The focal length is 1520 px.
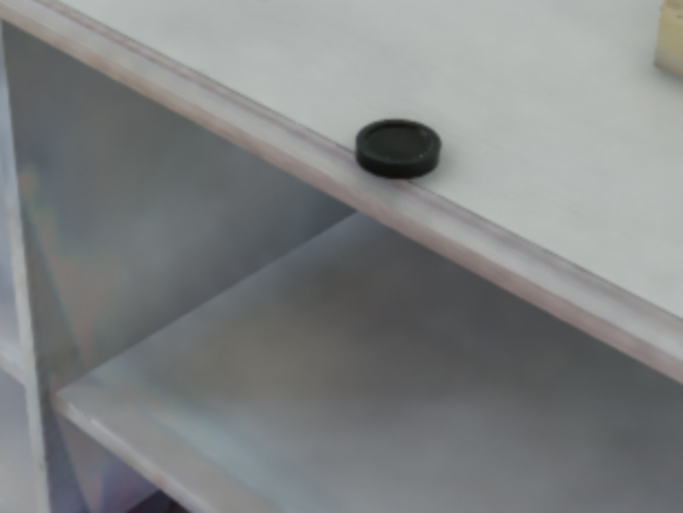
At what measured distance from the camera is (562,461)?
895mm

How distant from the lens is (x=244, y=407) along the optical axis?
0.916m

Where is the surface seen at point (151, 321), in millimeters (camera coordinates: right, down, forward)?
(-121, 41, 962)

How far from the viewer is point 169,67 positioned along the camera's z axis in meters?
0.640

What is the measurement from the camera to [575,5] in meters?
0.688

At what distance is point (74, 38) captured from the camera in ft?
2.194

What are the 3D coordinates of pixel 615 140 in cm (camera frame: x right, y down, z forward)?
(10.3, -4.4, 59.9)

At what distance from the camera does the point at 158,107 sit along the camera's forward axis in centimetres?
87.8

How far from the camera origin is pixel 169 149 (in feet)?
2.958

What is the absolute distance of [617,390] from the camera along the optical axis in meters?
0.948
